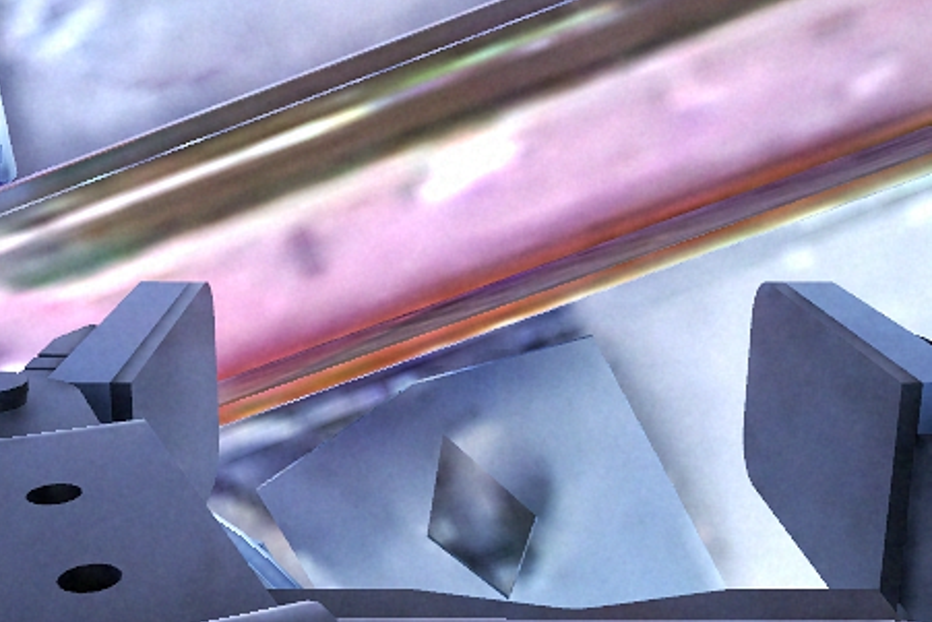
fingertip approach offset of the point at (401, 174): 12 centimetres
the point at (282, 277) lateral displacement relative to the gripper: left 3 centimetres
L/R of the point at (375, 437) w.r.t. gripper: left
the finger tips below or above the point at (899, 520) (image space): above
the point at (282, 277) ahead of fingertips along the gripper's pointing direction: 12 centimetres
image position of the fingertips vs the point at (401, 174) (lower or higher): lower
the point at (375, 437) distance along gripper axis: 12 centimetres
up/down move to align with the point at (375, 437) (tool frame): down 5 centimetres
